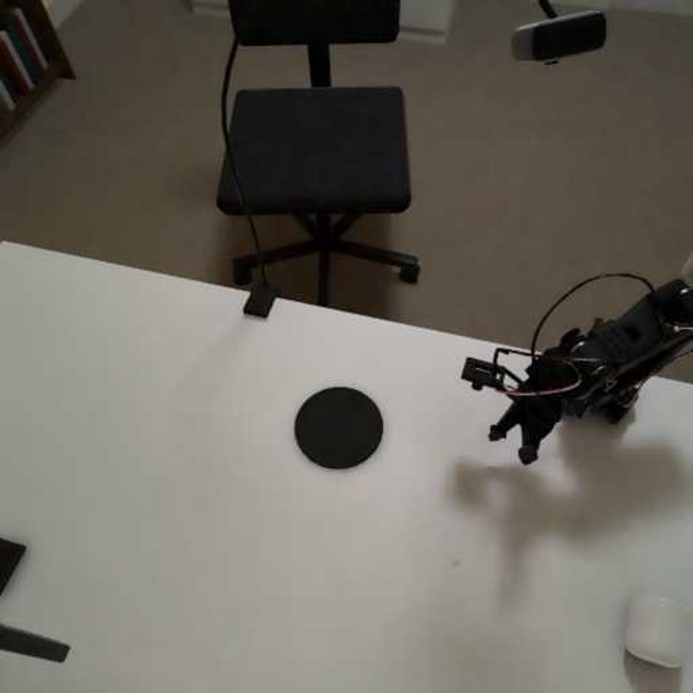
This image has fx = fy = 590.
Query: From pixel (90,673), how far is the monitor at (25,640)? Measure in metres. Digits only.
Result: 0.200
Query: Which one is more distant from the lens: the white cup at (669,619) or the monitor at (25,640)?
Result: white cup
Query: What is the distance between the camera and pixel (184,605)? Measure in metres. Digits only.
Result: 0.692
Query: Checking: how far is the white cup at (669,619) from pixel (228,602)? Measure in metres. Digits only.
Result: 0.478
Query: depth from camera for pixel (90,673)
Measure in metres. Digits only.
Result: 0.657
